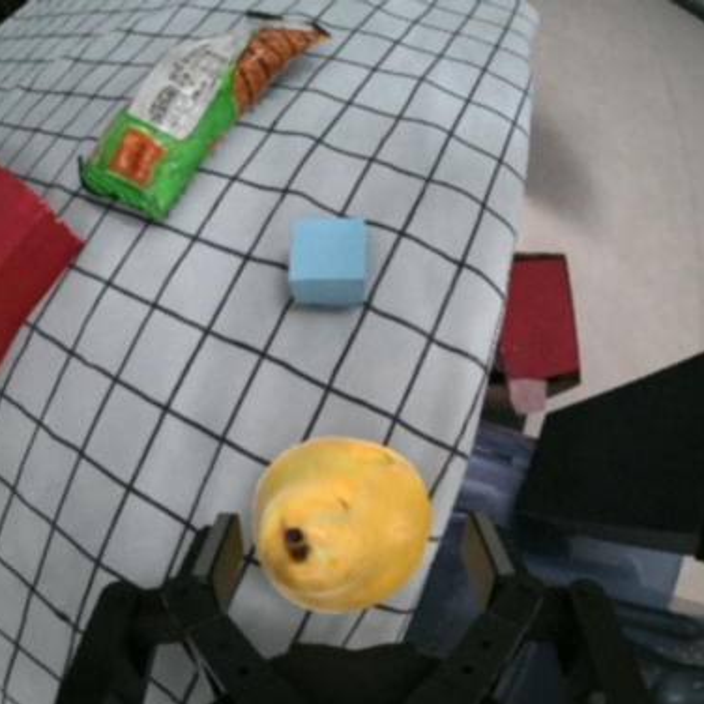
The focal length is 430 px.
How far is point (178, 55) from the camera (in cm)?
21.8
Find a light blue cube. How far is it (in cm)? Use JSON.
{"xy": [317, 261], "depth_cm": 19.9}
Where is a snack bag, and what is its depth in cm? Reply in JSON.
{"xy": [130, 165], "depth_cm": 22.3}
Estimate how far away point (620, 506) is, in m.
0.293
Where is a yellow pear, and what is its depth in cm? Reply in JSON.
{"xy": [349, 500], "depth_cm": 13.1}
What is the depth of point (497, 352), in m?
0.731
